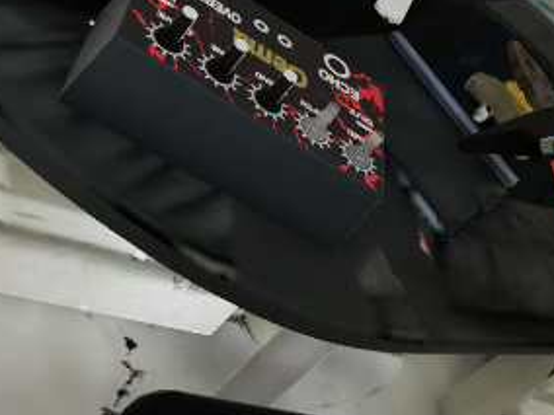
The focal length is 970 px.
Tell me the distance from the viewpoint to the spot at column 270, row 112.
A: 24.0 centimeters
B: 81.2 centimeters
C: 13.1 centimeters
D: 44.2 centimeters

D

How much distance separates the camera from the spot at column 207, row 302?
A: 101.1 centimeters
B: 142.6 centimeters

A

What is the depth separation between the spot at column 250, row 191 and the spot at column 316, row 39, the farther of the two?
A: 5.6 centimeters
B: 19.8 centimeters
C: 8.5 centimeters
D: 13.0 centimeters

D

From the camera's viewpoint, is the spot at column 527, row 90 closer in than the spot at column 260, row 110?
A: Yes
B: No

B

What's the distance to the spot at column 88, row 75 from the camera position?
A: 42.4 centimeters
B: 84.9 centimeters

A

